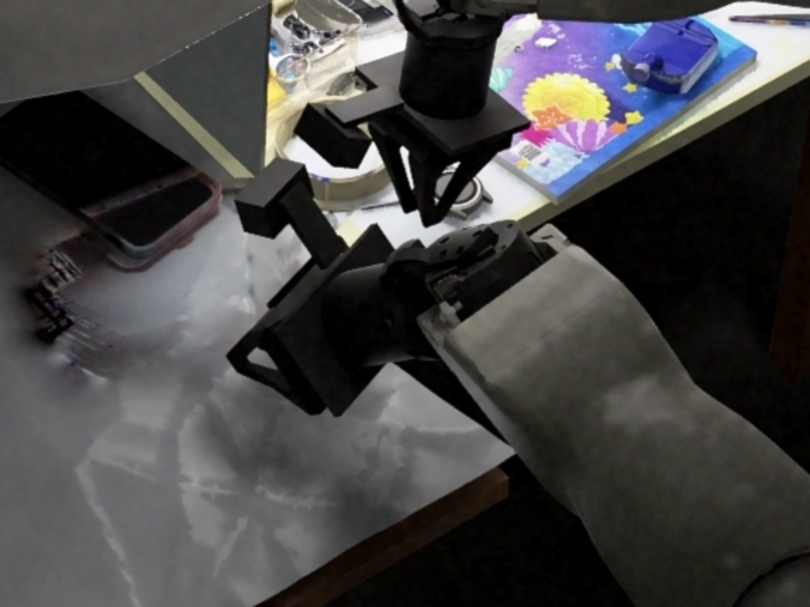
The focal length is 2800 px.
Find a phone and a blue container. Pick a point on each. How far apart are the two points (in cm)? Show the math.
Phone: at (157, 193), depth ≈ 187.0 cm
Blue container: at (692, 44), depth ≈ 198.7 cm
Gap in the image plane ≈ 38.7 cm
Depth gap = 198.7 − 187.0 = 11.7 cm
Total distance = √(gap in the image plane² + depth gap²) = √(38.7² + 11.7²) = 40.4 cm
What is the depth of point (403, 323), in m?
1.572
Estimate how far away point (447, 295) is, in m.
1.512
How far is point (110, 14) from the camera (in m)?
1.613
